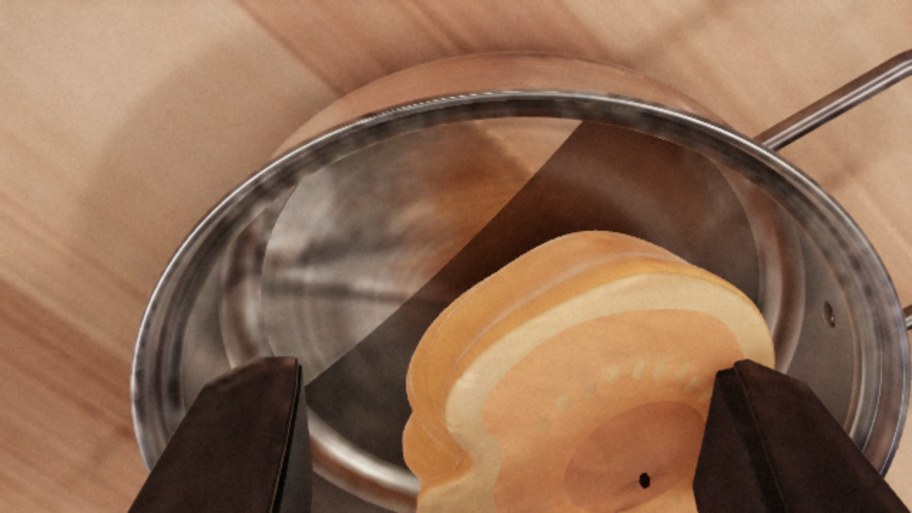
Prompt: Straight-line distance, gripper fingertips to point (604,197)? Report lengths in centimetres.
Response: Around 3.5 centimetres, I'd say.

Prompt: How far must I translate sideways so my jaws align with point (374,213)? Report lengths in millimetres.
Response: Roughly 19 millimetres left.

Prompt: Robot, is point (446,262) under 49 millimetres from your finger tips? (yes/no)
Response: Yes.

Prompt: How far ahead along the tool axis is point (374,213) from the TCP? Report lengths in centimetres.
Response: Approximately 2.4 centimetres.

